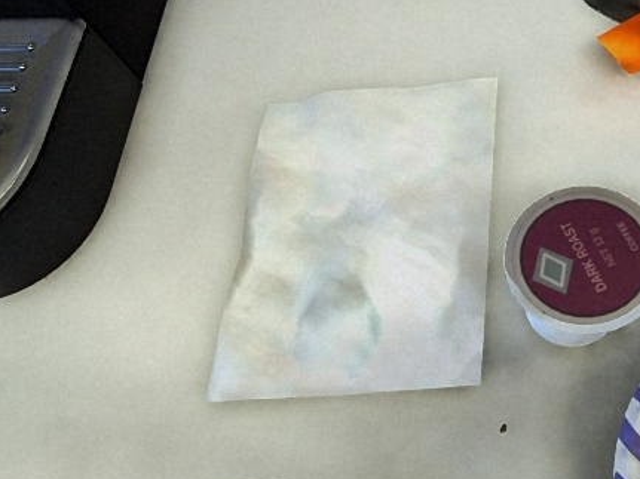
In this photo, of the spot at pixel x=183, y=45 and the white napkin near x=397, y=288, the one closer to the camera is the white napkin near x=397, y=288.
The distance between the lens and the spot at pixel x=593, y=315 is 14.4 cm.
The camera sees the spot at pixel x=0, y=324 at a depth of 27.5 cm.
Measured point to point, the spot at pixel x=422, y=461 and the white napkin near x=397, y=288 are 7.0 cm apart.
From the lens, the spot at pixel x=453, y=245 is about 21.4 cm away.
